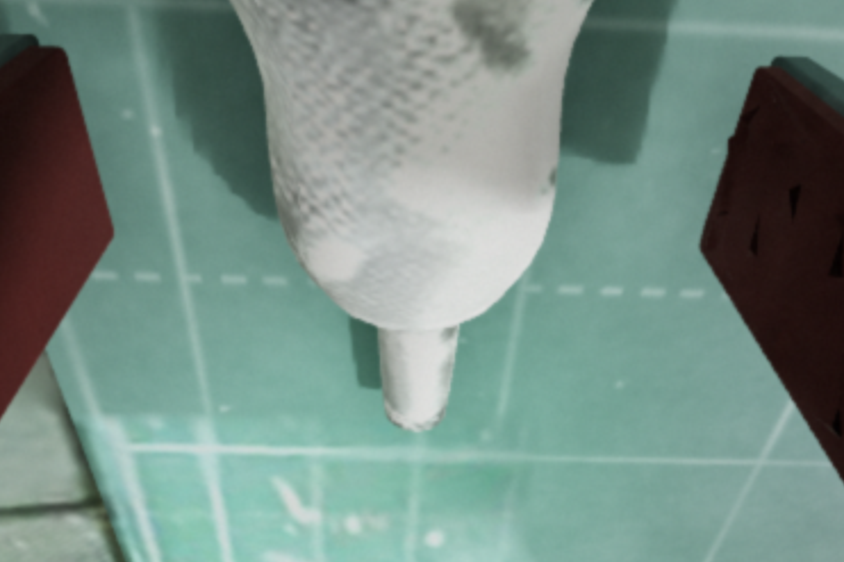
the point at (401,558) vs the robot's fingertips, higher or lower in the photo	lower
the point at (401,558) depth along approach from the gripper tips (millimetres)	15
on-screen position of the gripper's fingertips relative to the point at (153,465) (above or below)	above
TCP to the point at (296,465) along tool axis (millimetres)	14
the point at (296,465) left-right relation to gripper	left
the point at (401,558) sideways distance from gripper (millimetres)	left 2
